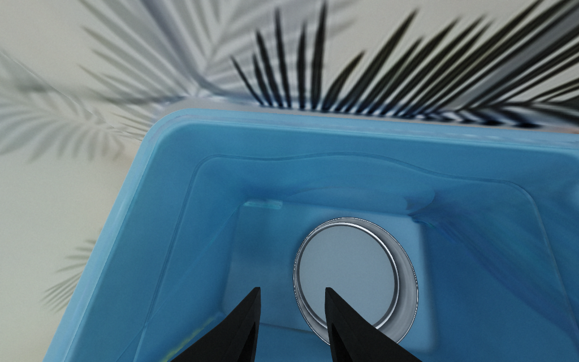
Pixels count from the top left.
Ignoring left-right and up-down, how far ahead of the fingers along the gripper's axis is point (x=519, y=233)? about 6.1 cm
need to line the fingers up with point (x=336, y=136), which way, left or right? right
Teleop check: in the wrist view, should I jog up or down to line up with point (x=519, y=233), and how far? 0.7 cm up
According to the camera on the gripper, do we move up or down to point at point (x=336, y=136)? up
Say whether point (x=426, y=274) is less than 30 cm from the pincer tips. yes
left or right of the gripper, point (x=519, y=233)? right
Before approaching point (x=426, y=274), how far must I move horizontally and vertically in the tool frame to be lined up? 18.7 cm right, 8.9 cm down
